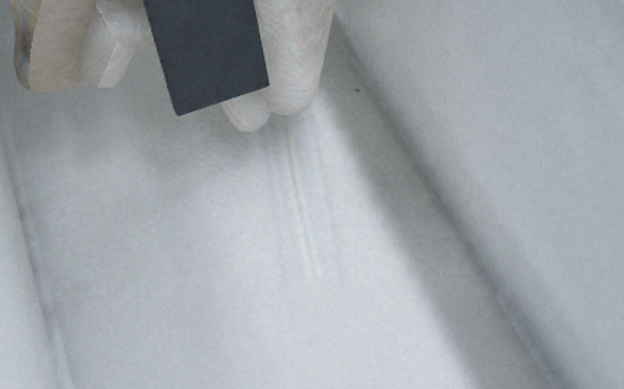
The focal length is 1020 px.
**Tell me which of pixel <600, 385> and pixel <312, 86> sits nearer to the lens.**
pixel <600, 385>

**10 in — is pixel <161, 22> closer than that to the camera?**
yep

**Nearer to camera: pixel <620, 267>, or pixel <473, 356>?**
pixel <620, 267>

